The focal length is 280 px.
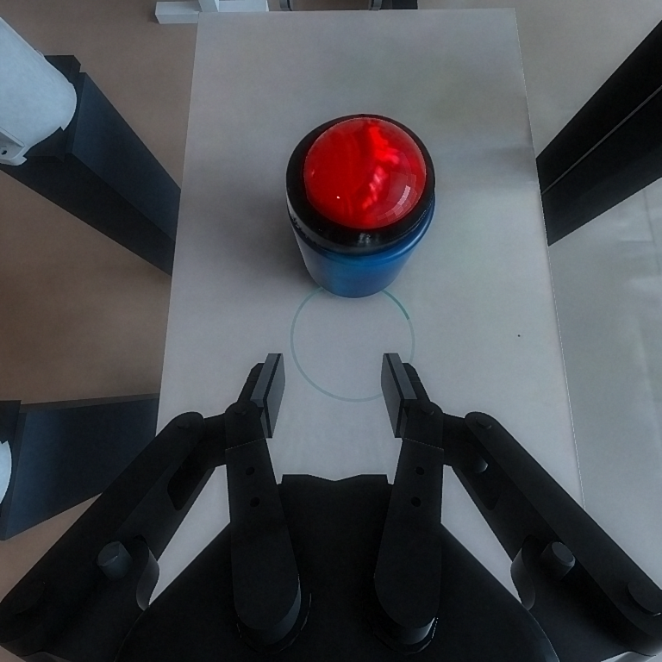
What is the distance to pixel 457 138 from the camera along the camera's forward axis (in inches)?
12.02

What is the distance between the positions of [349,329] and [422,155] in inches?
5.93

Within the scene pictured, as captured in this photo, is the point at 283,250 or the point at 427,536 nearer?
the point at 427,536

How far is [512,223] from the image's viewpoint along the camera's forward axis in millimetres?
288

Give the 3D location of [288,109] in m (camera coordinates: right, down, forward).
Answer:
(-0.048, -0.251, 0.314)

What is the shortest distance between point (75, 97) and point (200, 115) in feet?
0.847

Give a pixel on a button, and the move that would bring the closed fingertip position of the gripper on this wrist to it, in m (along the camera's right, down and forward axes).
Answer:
(336, 200), offset (0.002, -0.100, 0.023)

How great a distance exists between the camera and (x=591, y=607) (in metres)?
0.060

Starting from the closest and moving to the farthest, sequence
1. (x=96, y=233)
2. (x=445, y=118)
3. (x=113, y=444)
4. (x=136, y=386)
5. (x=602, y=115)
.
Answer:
(x=602, y=115) → (x=445, y=118) → (x=113, y=444) → (x=136, y=386) → (x=96, y=233)

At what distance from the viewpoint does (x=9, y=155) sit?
0.380m

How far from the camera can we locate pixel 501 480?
0.083m

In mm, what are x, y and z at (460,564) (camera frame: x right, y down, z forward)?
(29, 52, 62)

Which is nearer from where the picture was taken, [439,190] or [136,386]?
[439,190]

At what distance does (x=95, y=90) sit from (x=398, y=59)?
47.0 cm

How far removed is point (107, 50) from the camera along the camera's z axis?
1.251 m

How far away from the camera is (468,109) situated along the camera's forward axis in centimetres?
31.1

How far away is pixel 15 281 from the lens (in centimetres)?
107.0

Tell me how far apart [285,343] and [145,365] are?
97.9 centimetres
